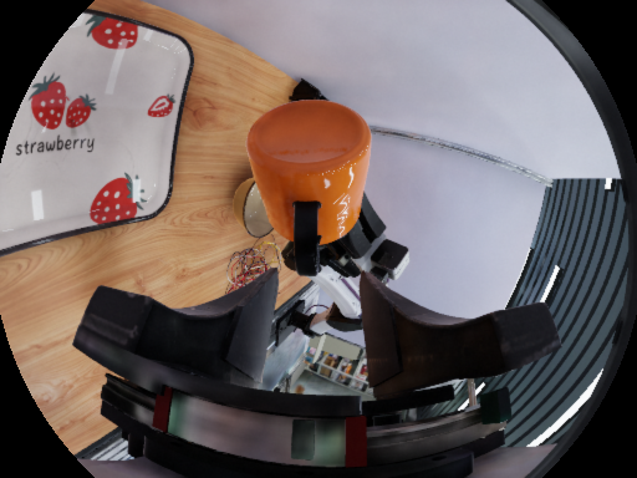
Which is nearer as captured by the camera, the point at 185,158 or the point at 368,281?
the point at 368,281

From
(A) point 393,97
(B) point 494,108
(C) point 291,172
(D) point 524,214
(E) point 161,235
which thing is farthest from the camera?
(D) point 524,214

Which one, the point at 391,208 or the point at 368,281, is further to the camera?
the point at 391,208

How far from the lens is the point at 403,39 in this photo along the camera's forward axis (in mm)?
219

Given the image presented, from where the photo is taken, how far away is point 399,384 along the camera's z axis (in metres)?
0.070

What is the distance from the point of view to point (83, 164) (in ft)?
0.490

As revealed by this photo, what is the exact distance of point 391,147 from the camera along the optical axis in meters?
0.852

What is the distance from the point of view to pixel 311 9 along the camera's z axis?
0.613ft

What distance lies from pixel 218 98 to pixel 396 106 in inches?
18.67

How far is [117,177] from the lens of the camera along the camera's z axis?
0.199 meters

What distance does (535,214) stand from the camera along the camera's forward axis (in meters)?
0.633

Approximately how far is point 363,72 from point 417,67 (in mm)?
122

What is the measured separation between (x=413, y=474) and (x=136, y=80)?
36.9 centimetres

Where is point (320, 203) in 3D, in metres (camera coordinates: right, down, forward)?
(0.001, -0.022, 0.137)

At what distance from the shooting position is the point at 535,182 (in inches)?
23.88

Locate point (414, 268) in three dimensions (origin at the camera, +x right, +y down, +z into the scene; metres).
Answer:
(0.422, 0.128, 0.920)

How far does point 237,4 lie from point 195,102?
166 mm
